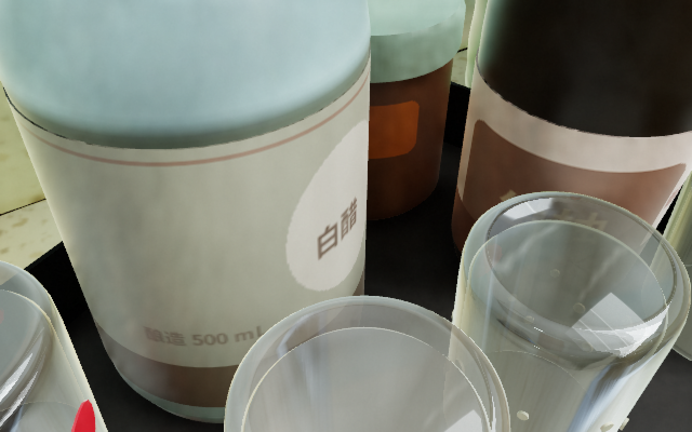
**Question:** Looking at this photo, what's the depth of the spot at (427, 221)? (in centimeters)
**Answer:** approximately 25.5 cm

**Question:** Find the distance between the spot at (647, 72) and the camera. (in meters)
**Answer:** approximately 0.131 m

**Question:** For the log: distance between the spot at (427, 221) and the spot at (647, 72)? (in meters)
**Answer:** approximately 0.132 m

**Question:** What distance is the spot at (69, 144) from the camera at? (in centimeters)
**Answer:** approximately 12.3 cm

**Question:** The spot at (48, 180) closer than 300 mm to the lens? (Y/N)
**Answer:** Y

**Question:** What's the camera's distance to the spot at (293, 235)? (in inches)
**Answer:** approximately 5.7 in

